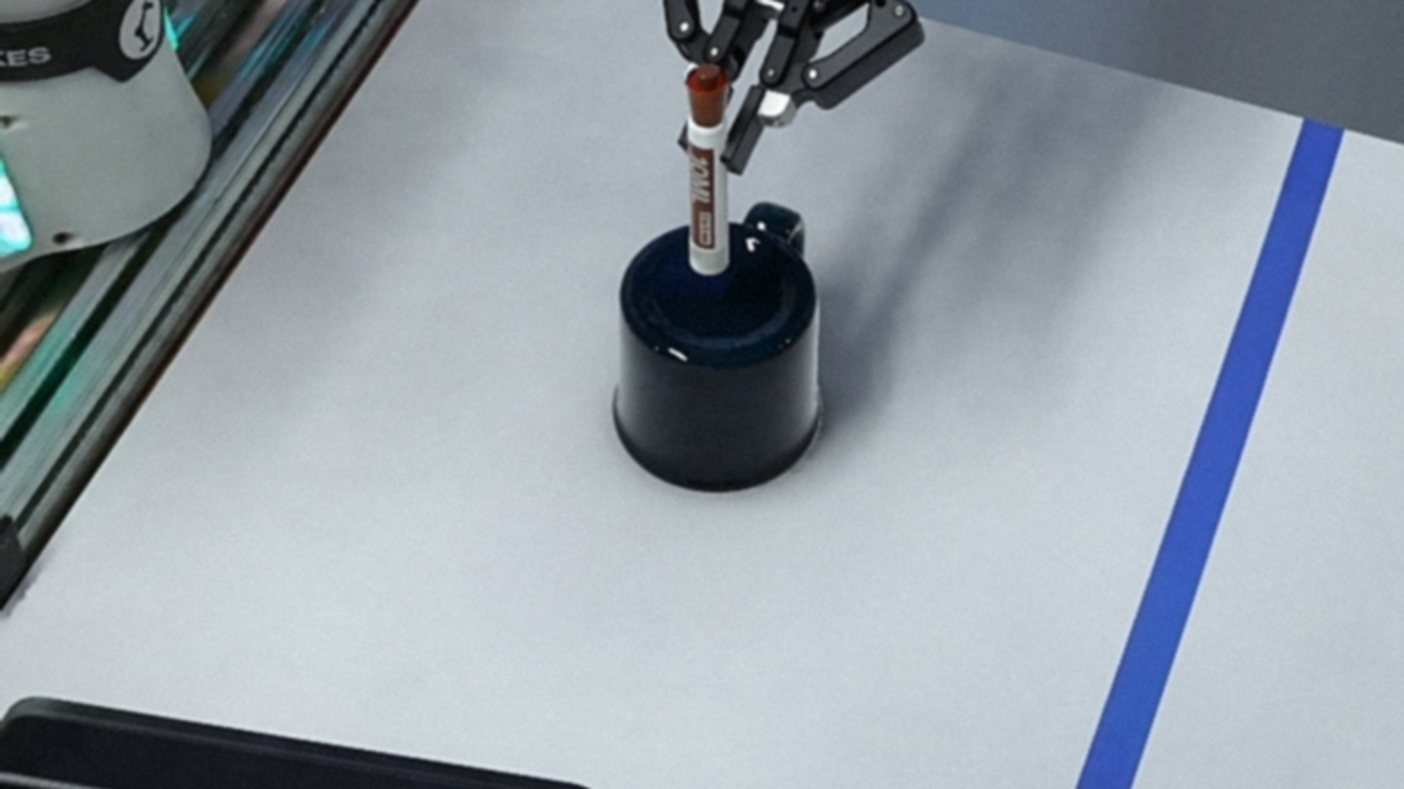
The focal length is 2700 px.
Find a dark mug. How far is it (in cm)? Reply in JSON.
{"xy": [692, 385], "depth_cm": 126.1}
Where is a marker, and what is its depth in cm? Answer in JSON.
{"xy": [708, 210], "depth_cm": 121.9}
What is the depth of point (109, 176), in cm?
132.0
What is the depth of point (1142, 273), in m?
1.431
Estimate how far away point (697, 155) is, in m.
1.195
